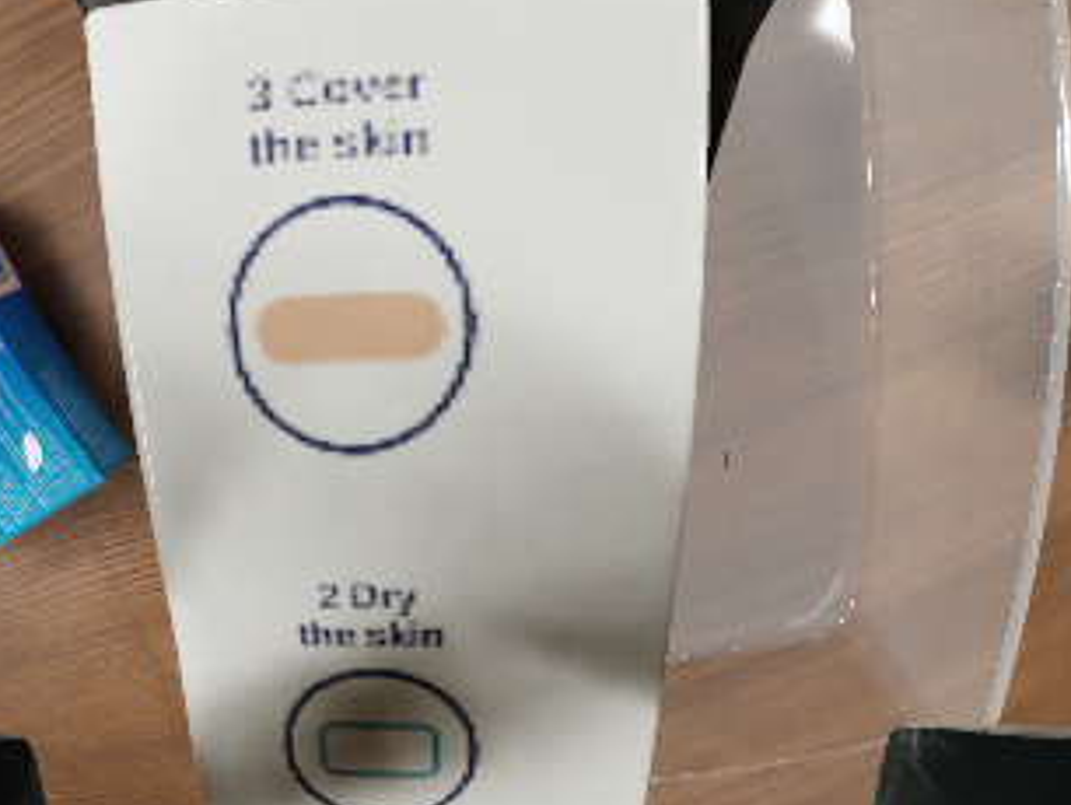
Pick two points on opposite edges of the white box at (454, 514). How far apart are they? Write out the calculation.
Actual span ≈ 3.5 cm
Edge pixels: (151, 514), (685, 514)
Span in pixels = 685 − 151 = 534 px
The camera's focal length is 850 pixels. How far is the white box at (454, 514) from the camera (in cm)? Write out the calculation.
Depth = focal length × actual span / span in pixels = 850 × 3.5 / 534 = 5.6 cm
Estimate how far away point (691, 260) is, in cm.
4.8
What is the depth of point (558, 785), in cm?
6.3
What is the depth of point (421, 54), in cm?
4.6
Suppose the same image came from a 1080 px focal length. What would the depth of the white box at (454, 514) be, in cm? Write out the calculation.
Depth = focal length × actual span / span in pixels = 1080 × 3.5 / 534 = 7.1 cm
